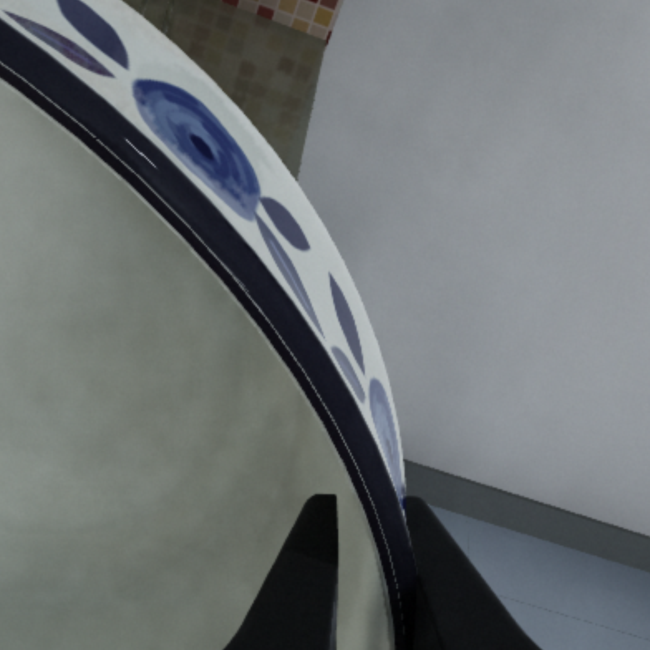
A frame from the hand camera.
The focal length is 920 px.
- farther from camera (pixel x=402, y=518 vs pixel x=38, y=609): Pixel x=38, y=609.
- sensor-to-pixel x=271, y=62 distance: 115 centimeters.
- distance camera to pixel x=183, y=218: 7 centimeters.
- pixel x=224, y=264 range from camera: 7 centimeters.
- depth at pixel x=100, y=536: 17 centimeters.
- pixel x=634, y=423 depth value: 165 centimeters.
- point-to-point distance pixel x=271, y=62–pixel x=183, y=218: 113 centimeters.
- dist pixel x=100, y=536 to pixel x=38, y=609: 2 centimeters.
